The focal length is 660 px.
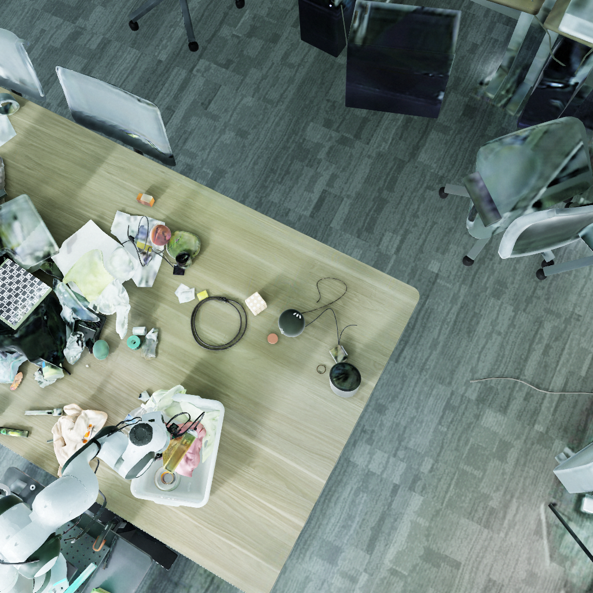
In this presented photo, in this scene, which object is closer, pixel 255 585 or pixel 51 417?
pixel 255 585

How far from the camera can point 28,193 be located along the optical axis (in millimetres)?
2679

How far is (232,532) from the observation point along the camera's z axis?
225.8 cm

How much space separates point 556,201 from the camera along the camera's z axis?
9.250ft

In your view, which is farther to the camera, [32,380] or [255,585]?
[32,380]

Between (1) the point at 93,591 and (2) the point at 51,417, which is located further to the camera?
(2) the point at 51,417

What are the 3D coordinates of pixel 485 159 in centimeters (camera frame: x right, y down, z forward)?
(81.9, -59.3, 287.4)

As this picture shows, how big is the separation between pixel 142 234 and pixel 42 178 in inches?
19.96

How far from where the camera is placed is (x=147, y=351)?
2453 millimetres

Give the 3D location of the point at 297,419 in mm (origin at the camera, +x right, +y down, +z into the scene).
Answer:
(3, 438, 2361)

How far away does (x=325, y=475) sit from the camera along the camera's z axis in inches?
90.54

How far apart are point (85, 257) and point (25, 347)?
39.9cm

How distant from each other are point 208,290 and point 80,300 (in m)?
0.474

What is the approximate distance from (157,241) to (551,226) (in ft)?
5.067

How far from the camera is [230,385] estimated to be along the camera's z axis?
7.900 ft

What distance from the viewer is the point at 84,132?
275.1 centimetres

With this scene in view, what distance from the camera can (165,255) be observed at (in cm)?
256.8
